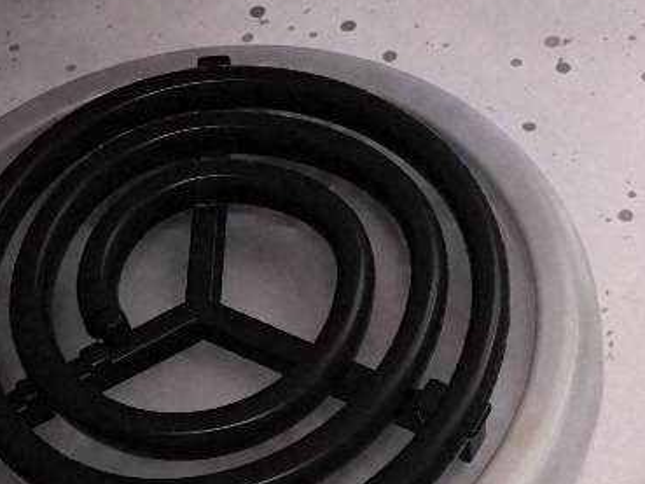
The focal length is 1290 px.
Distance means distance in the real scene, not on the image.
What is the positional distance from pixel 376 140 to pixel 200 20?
0.065 meters

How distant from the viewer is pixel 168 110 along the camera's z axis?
0.800 ft

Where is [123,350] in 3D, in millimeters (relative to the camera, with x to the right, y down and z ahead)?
(-33, 18, 213)

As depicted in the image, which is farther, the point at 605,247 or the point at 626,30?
the point at 626,30

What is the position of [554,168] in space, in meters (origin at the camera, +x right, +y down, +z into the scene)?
(0.044, -0.014, 0.243)

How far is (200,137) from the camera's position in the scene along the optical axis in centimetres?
23.4

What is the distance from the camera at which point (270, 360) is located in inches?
8.33

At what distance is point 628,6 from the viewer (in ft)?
0.878

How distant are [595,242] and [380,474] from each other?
0.069 meters

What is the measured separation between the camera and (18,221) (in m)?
0.231

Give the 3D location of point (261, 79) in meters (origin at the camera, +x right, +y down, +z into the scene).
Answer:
(-0.011, -0.030, 0.240)

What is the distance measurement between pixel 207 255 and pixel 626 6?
0.353 ft

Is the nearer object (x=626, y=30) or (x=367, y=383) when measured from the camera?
(x=367, y=383)

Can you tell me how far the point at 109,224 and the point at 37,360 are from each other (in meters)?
0.028

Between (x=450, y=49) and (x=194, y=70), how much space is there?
5.5 cm

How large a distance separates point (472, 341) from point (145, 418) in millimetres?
51

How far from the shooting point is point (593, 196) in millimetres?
237

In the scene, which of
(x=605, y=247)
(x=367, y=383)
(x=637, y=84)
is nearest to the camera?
(x=367, y=383)

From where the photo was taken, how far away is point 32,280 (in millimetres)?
216

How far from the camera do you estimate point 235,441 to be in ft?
0.641

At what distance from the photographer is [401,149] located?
22.9 cm

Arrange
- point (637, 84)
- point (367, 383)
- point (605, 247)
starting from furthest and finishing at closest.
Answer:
point (637, 84), point (605, 247), point (367, 383)

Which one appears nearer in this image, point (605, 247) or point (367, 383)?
point (367, 383)
